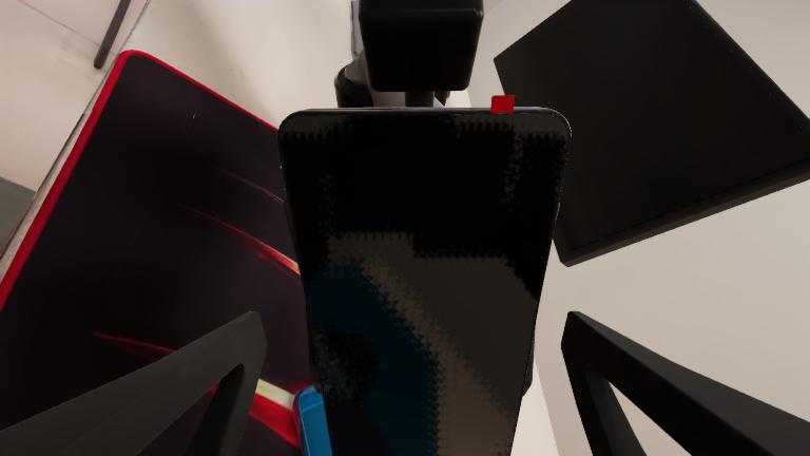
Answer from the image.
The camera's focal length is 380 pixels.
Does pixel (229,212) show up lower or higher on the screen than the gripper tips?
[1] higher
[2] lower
[1] higher
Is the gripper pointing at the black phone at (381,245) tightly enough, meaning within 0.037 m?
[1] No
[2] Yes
[2] Yes
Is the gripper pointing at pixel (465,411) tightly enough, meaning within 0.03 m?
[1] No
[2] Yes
[1] No
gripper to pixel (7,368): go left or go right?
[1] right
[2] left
[2] left
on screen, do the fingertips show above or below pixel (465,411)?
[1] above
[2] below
[1] above
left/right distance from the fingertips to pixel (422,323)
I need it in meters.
Right: 0.003 m
